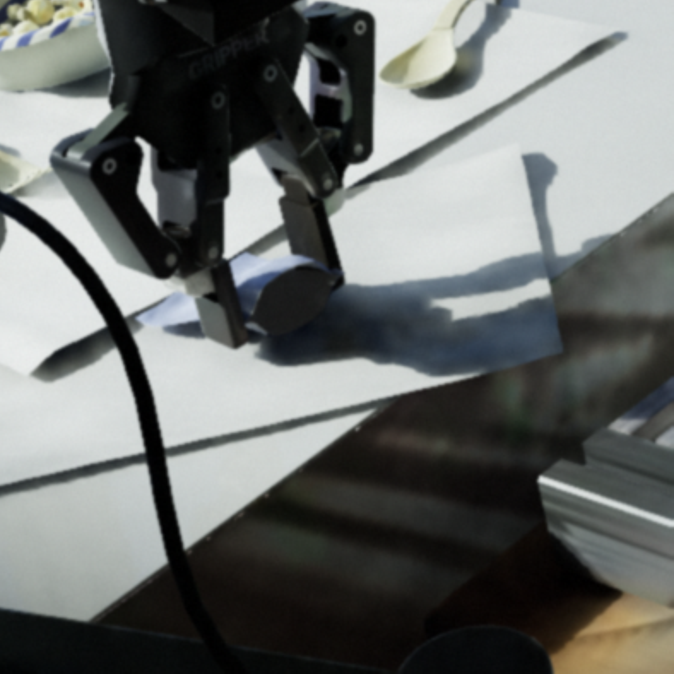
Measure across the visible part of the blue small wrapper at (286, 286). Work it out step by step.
Actual span ≈ 3.1 cm
Endpoints: (285, 334), (287, 255)
Span in the image = √((287 - 285)² + (334 - 255)²) = 79 px
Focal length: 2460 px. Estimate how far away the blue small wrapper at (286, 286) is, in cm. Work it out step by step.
Distance = focal length · actual span / span in the image = 2460 · 3.1 / 79 = 96.5 cm
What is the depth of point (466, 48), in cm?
115.6
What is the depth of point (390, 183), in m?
1.04
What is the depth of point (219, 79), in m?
0.89
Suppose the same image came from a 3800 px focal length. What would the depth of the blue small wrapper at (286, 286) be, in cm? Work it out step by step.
Distance = focal length · actual span / span in the image = 3800 · 3.1 / 79 = 149.1 cm
